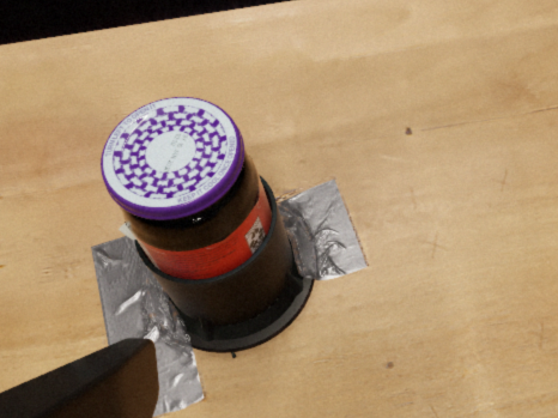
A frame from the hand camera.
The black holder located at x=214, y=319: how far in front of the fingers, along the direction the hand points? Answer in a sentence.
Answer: The approach-axis offset between the TCP and the black holder located at x=214, y=319 is 10.6 inches.
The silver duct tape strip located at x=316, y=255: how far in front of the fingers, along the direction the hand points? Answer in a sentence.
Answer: The approach-axis offset between the TCP and the silver duct tape strip located at x=316, y=255 is 12.5 inches.
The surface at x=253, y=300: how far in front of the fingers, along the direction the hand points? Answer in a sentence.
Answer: The approach-axis offset between the TCP and the surface at x=253, y=300 is 10.5 inches.
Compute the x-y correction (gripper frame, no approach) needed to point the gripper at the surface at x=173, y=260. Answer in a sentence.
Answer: The in-plane displacement from the gripper axis to the surface at x=173, y=260 amounts to 4.5 inches left and 2.7 inches down.
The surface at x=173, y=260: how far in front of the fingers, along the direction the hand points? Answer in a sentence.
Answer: The approach-axis offset between the TCP and the surface at x=173, y=260 is 8.9 inches.
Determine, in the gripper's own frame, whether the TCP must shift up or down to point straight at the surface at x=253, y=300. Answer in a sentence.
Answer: In gripper coordinates, the vertical direction toward the surface at x=253, y=300 is down.
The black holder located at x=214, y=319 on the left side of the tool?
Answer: Yes.
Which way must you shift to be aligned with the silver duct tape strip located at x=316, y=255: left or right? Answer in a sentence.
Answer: With respect to the fingers, the silver duct tape strip located at x=316, y=255 is located on the left.
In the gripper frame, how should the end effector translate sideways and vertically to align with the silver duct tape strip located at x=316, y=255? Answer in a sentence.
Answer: To line the gripper up with the silver duct tape strip located at x=316, y=255 in its own frame, it should move 2.0 inches left and 3.9 inches down.
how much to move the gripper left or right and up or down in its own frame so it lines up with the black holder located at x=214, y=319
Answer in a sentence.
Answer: In the gripper's frame, pointing the fingers straight at the black holder located at x=214, y=319 calls for a shift of 4.2 inches left and 4.7 inches down.
